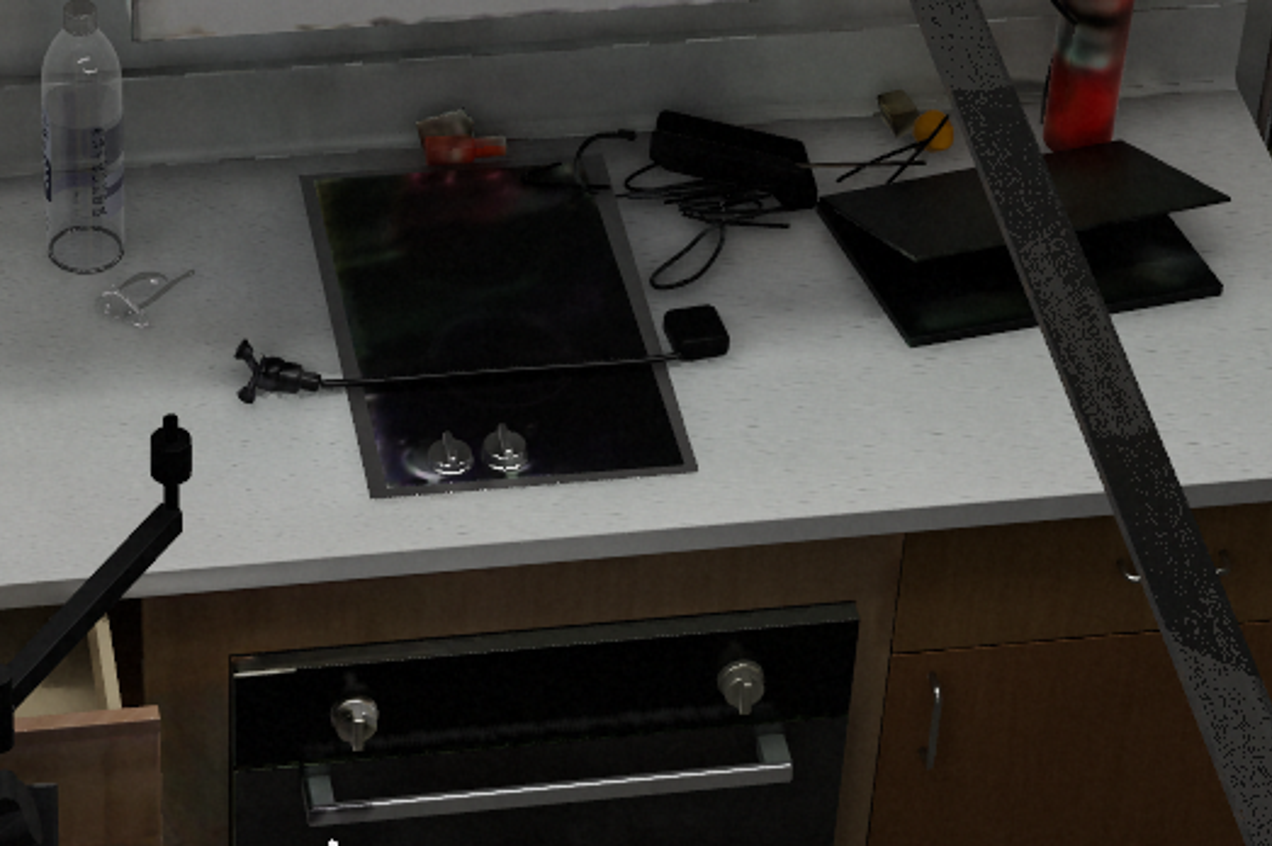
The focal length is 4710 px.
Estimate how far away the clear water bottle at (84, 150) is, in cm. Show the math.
Actual size: about 7.6 cm
Edges: (44, 150), (123, 150)
Apparent size = 123 - 44 = 79 px
Distance = focal length * actual size / apparent size = 4710 * 7.6 / 79 = 453.1 cm
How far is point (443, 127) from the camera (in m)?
4.763
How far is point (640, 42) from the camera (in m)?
4.770
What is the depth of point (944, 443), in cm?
447.0
